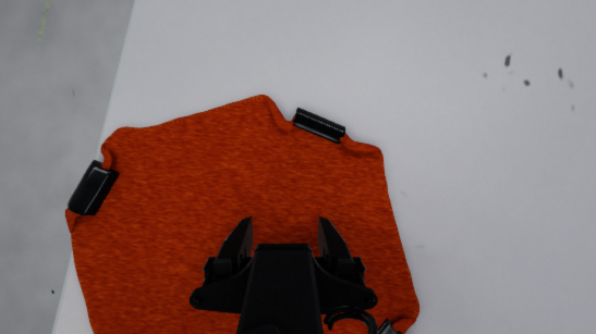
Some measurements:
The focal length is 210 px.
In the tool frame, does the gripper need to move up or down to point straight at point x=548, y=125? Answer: up
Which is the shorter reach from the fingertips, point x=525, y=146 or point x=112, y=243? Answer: point x=112, y=243
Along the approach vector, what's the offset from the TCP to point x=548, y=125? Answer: 0.047 m
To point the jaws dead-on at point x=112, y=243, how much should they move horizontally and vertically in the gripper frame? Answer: 0.163 m left, 0.024 m down
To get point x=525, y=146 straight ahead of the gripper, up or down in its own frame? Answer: up
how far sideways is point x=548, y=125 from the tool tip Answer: 0.252 m right
